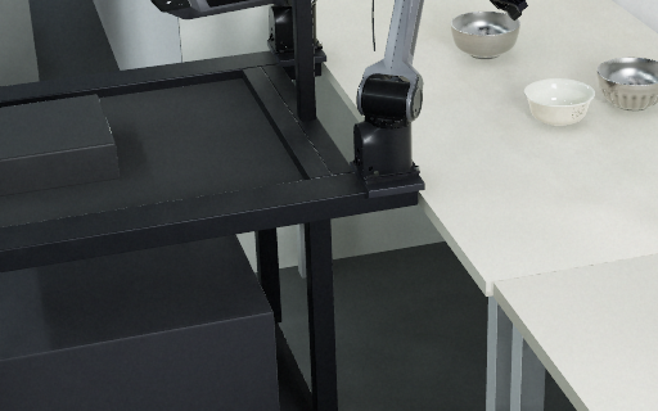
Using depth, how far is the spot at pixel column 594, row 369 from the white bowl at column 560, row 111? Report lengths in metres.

approximately 0.76 m

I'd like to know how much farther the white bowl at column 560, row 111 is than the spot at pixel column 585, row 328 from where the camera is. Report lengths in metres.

approximately 0.56 m

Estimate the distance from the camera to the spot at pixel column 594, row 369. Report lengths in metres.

approximately 1.90 m

